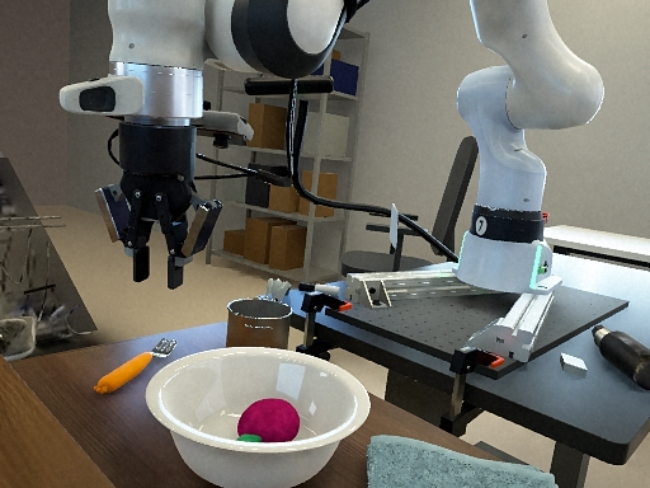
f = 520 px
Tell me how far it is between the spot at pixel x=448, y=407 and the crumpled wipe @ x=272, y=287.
approx. 350mm
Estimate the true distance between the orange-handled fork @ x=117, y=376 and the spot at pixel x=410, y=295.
approx. 536mm
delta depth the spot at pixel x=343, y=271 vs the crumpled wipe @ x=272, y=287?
approx. 1503mm
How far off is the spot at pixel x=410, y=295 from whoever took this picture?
approx. 959mm
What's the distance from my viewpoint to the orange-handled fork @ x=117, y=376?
approx. 600mm
